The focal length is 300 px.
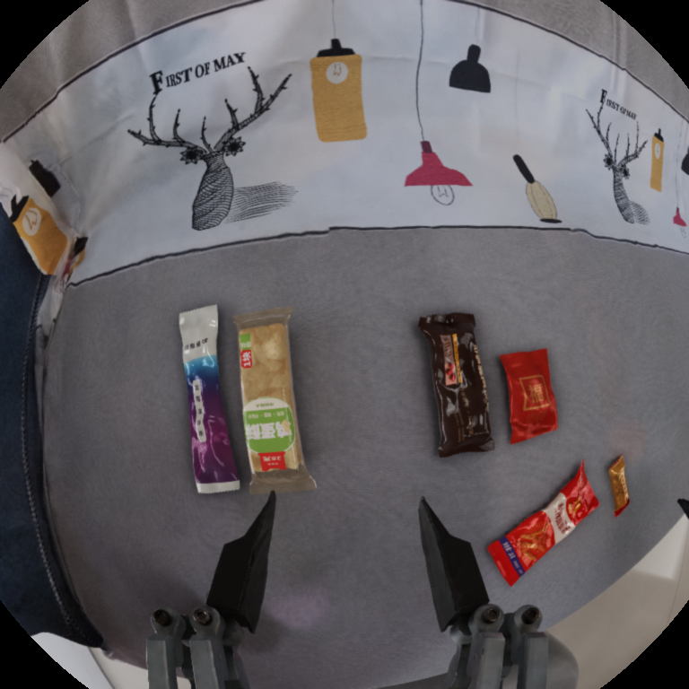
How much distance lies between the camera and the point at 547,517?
0.190 metres

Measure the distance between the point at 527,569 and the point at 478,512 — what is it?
0.295ft

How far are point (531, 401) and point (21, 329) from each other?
547 mm

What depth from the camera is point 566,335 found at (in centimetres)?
24.4

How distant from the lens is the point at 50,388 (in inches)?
8.97

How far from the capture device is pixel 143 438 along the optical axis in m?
0.222

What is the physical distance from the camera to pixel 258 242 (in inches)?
10.59

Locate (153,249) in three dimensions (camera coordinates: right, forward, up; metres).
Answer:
(-0.208, 0.264, 0.103)

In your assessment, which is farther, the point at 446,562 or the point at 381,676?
the point at 381,676

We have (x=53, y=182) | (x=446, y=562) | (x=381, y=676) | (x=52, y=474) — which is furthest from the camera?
(x=53, y=182)

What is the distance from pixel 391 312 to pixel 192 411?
0.622ft

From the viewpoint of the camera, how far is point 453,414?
21.3cm

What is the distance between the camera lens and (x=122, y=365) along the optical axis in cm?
23.9

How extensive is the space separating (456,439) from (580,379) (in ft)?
0.530

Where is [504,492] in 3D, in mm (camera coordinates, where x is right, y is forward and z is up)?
(139, 207, -128)

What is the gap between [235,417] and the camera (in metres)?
0.234

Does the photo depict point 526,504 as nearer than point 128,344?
Yes
